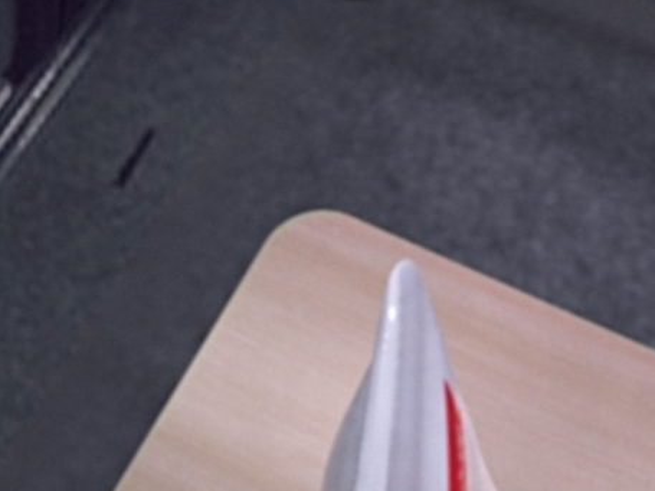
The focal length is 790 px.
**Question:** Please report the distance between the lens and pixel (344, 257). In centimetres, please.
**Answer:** 37.9cm

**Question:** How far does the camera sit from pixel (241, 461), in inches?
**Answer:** 13.5in

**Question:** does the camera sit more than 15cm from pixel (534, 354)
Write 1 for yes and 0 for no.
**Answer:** 1

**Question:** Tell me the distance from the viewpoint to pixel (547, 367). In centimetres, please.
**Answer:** 34.3cm

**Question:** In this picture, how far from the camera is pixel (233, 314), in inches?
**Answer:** 14.7in

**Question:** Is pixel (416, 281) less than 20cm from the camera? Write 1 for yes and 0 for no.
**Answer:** 1

